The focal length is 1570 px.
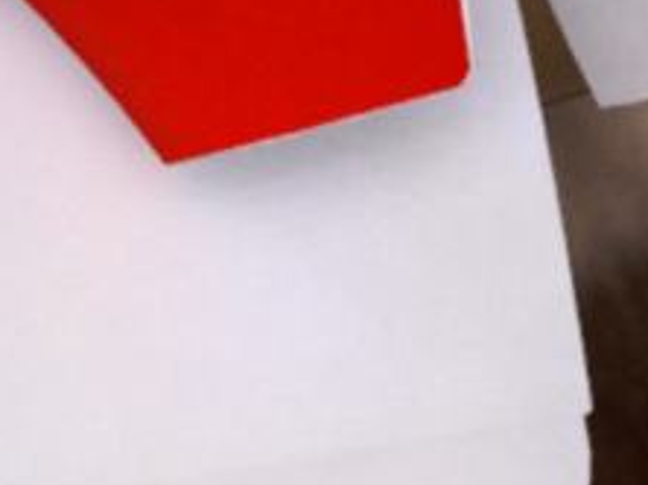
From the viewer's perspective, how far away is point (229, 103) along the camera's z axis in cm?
9.8

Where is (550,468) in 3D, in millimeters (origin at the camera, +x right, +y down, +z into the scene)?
(15, 15, 106)

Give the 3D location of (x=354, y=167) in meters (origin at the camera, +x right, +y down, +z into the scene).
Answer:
(0.002, -0.005, 0.106)

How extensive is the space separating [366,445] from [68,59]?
32 millimetres

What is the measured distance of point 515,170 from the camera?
0.110 meters

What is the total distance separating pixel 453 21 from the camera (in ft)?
0.291

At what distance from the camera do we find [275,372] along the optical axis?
4.01 inches

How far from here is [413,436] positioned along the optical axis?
4.09 inches

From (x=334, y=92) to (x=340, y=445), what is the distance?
0.078 feet

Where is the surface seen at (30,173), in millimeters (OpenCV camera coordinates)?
(-19, -4, 100)

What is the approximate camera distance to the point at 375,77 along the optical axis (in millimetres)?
93

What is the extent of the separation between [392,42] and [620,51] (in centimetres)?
3.3

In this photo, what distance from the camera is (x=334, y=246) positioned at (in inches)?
4.11

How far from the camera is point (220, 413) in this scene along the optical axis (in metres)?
0.101

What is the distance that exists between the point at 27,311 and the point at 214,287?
1.2 cm

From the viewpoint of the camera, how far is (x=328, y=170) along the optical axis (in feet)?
0.345

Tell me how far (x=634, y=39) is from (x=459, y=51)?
0.032m
